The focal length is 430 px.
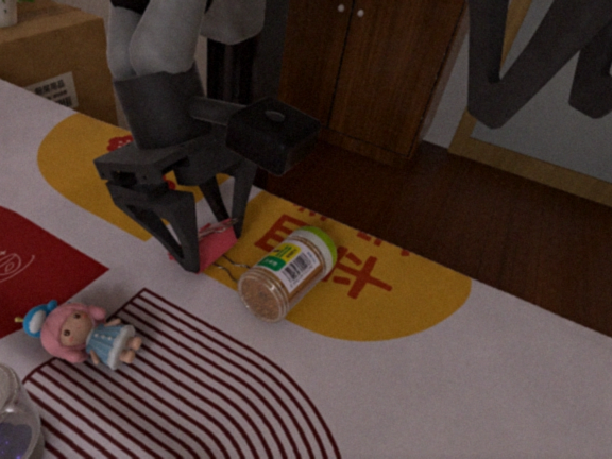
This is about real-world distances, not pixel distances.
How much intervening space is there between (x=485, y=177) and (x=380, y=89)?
679mm

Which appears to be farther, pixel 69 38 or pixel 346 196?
pixel 346 196

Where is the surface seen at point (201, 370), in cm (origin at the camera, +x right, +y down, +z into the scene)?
(-6.9, 9.2, 27.5)

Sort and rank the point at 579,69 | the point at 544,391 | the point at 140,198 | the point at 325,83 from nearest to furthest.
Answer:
the point at 579,69 < the point at 140,198 < the point at 544,391 < the point at 325,83

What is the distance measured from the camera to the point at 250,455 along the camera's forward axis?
24.0 cm

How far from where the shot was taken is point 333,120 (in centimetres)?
194.2

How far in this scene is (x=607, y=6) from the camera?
114mm

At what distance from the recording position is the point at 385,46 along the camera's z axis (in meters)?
1.68

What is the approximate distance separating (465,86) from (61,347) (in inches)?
83.39

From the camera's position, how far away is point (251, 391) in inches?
10.63

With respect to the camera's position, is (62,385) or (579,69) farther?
(62,385)

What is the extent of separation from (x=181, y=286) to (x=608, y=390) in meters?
0.32

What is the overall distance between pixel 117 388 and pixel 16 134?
0.34 m

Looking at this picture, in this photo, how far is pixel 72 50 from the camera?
87.4cm

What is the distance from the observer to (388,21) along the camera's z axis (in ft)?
5.33

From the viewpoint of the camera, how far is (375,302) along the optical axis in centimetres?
34.5

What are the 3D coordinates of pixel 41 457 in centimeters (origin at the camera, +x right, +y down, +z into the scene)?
(-14.1, 12.2, 21.9)
